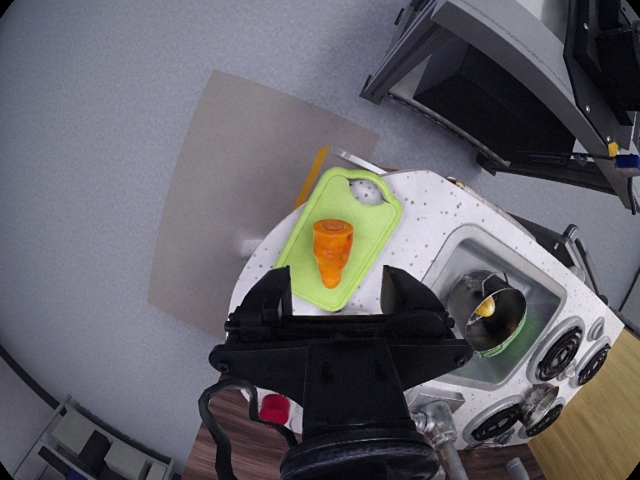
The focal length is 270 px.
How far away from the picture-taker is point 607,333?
302 millimetres

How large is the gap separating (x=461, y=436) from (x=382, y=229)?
44.6cm

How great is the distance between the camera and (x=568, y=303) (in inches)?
10.62

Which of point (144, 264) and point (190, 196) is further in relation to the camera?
point (144, 264)

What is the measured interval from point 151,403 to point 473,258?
1.683m

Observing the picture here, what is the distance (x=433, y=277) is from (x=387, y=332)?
17.9 cm

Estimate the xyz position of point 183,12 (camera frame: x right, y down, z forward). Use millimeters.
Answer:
(-455, -761, 582)

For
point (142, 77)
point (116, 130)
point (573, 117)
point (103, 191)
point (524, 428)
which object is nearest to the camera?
point (573, 117)

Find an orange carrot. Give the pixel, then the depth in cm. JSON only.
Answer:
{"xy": [328, 245], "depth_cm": 19.7}

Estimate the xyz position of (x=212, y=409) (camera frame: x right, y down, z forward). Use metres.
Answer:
(-0.155, 0.244, 0.310)

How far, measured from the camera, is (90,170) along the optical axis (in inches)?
29.07

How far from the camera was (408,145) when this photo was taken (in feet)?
2.403

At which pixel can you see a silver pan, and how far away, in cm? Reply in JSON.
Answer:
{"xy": [534, 401], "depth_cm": 29.3}

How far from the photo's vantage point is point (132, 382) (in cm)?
106.9

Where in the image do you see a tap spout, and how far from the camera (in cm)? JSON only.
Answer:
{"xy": [449, 459], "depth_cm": 21.1}

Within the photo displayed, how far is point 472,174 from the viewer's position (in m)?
0.754

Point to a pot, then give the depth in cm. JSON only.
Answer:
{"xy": [507, 299], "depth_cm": 30.8}

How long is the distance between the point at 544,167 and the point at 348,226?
542 millimetres

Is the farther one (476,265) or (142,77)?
(142,77)

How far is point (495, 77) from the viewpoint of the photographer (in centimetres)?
30.3

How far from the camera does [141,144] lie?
72.1cm
